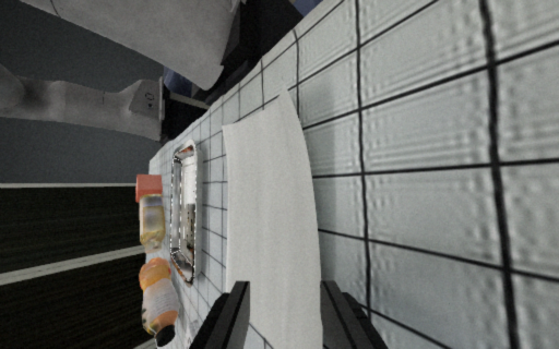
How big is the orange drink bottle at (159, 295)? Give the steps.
Actual size ≈ 17.1 cm
Opposite edges: (157, 257), (162, 329)
Size in pixels = √((162 - 157)² + (329 - 257)²) = 72 px
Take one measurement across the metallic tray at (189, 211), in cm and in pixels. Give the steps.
Actual size ≈ 25.6 cm
Opposite edges: (184, 283), (187, 140)
Size in pixels = √((187 - 184)² + (283 - 140)²) = 143 px
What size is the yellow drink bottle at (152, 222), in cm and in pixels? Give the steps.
Actual size ≈ 15.2 cm
Opposite edges: (152, 194), (152, 241)
Size in pixels = 241 - 194 = 47 px
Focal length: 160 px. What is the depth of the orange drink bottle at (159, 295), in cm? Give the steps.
Depth = focal length × actual size / size in pixels = 160 × 17.1 / 72 = 38.0 cm
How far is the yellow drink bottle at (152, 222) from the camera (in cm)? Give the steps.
Depth = focal length × actual size / size in pixels = 160 × 15.2 / 47 = 51.7 cm
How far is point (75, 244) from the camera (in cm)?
93.6
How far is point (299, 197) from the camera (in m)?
0.12
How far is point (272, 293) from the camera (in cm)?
14.8
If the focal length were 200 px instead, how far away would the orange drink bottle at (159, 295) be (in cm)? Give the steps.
Depth = focal length × actual size / size in pixels = 200 × 17.1 / 72 = 47.5 cm
